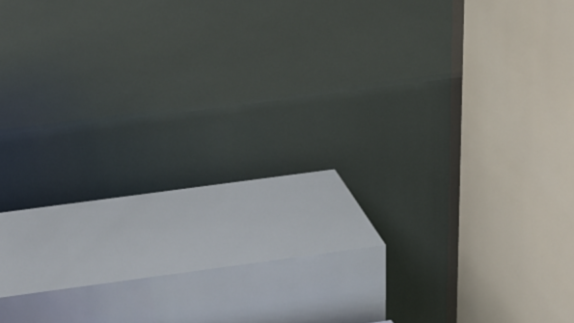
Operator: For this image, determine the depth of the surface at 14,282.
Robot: 18.9 in.
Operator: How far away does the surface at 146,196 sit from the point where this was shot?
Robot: 21.7 in.
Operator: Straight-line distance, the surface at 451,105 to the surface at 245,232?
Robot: 6.0 in.
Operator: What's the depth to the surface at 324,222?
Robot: 20.5 in.
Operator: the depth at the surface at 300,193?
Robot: 21.6 in.
